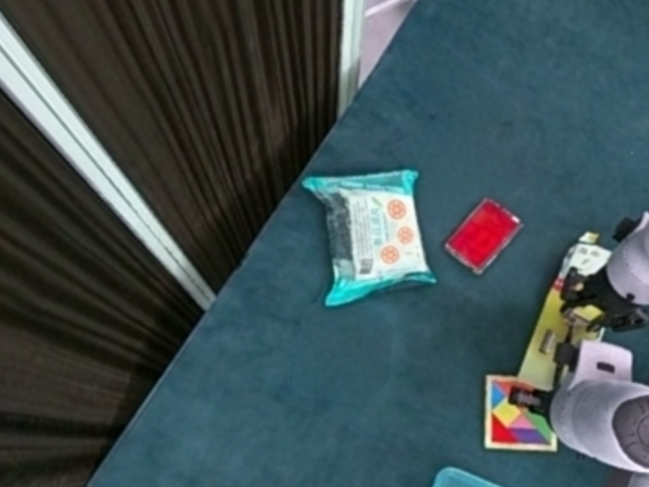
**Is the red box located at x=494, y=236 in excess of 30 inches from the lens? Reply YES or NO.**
YES

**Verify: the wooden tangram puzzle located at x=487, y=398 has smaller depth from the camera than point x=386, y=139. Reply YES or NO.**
YES

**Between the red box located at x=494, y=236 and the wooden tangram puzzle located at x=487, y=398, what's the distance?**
It comes to 11.1 inches.

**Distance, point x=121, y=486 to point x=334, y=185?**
They're about 23.6 inches apart.

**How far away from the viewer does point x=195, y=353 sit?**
Its depth is about 41.1 inches.

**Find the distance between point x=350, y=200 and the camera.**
That's 42.6 inches.

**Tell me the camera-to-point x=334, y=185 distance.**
It's roughly 43.9 inches from the lens.

